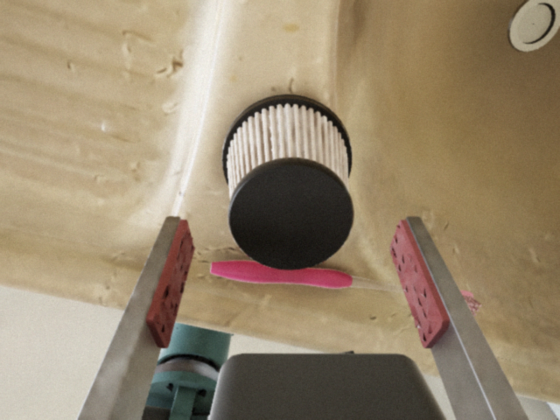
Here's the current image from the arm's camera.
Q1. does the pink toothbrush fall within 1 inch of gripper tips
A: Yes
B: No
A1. B: No

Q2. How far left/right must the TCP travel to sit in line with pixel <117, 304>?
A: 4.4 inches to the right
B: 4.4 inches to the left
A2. B: 4.4 inches to the left

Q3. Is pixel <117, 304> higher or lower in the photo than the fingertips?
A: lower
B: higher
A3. A: lower

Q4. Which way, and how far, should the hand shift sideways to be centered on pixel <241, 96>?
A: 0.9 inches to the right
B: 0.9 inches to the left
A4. B: 0.9 inches to the left

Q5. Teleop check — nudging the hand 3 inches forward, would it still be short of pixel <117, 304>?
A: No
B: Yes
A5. A: No

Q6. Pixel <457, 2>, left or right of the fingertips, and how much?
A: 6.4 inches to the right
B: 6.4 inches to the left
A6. A: 6.4 inches to the right

